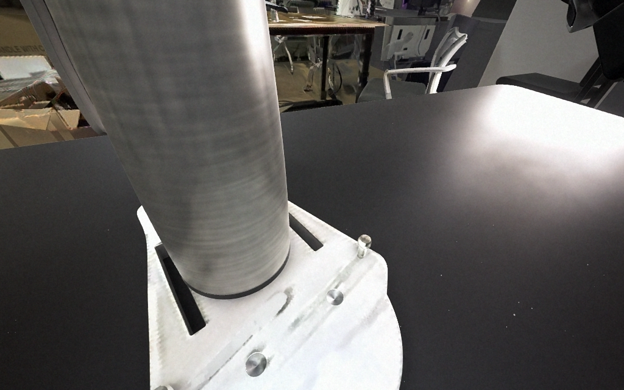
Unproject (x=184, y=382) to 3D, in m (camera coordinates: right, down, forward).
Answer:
(-0.077, 0.113, 0.144)

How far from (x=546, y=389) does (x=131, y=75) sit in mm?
295

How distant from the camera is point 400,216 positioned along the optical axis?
0.29m

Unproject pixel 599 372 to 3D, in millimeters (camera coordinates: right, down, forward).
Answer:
(207, 127, 172)

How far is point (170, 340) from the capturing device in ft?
0.53

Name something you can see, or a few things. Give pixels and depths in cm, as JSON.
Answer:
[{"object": "silver thermos flask", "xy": [197, 159], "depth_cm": 10.7}]

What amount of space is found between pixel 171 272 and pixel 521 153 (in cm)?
54.5

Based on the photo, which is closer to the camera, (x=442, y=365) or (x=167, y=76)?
(x=167, y=76)

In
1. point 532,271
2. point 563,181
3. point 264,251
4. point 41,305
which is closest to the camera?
point 264,251

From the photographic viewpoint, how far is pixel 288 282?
19.5 centimetres

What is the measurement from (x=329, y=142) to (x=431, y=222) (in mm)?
216

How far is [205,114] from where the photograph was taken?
0.319 ft

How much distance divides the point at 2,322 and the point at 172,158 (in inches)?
8.87

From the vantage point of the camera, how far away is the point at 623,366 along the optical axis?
6.91 inches

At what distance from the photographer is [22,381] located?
6.21 inches

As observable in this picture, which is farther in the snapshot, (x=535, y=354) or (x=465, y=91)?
(x=465, y=91)

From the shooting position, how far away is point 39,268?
0.721ft

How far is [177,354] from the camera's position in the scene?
15.4 centimetres
